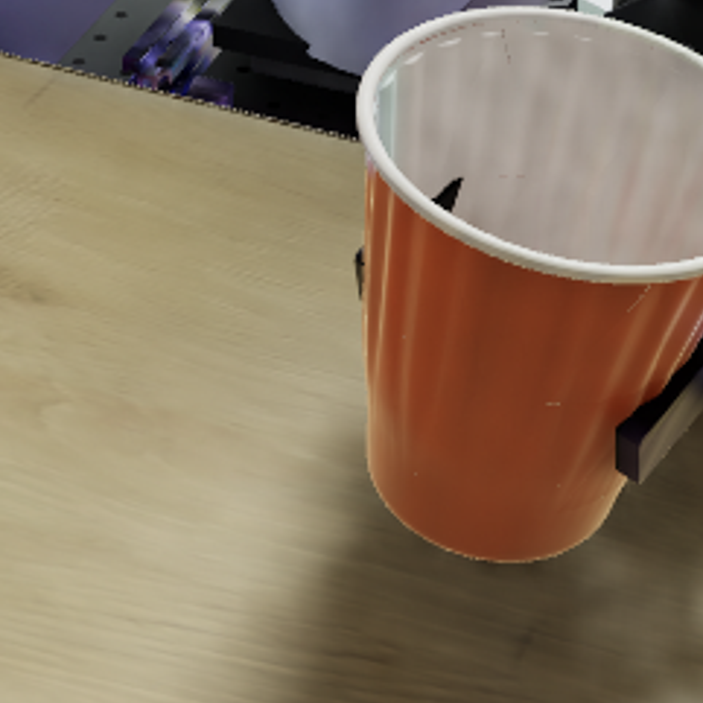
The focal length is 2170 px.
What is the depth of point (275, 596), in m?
0.558
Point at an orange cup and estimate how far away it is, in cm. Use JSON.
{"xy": [526, 331], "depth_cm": 46.8}
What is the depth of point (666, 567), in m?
0.575
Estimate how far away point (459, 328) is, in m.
0.474
